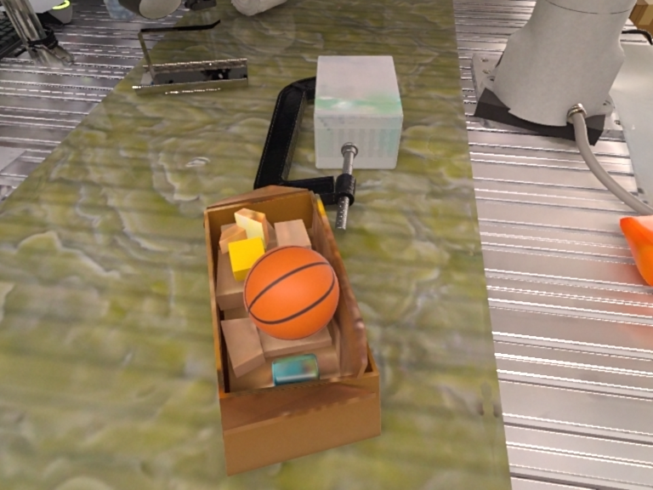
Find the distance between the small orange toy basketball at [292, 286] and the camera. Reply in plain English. Maybe 24.3 cm.
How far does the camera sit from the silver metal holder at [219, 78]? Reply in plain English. Depth: 74.2 cm.
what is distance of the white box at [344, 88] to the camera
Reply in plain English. 55.2 cm, roughly.
